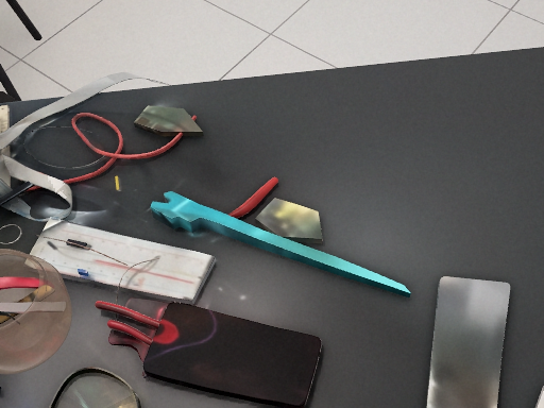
### Which object, the spot at pixel x=73, y=353 or the white ribbon cable @ x=53, y=108, has more distance to the camera?
The white ribbon cable @ x=53, y=108.

### Which object, the black phone @ x=268, y=367 or the red rod @ x=252, y=201, has more distance to the camera?
The red rod.

### Which object, the long turquoise tapered bar @ x=228, y=226 or the spot at pixel x=461, y=96, has more distance to the camera?
The spot at pixel x=461, y=96.

### What's the distance to the white breadboard @ x=73, y=241 from the camera position?
68.8 cm.

### Tell me if the small flat angular plate @ x=275, y=220 is nearer to the camera than 50 cm. Return a boolean.
False

### What's the 3D distance the white breadboard @ x=73, y=241 to the long turquoise tapered bar @ x=228, y=226?
15.4 cm.

### As seen in the photo, which lies farther from the camera: the spot at pixel x=463, y=67 or the spot at pixel x=521, y=349?
The spot at pixel x=463, y=67.

### How far does the spot at pixel x=357, y=350 lie from the point of view of this shot?
63.2 cm.

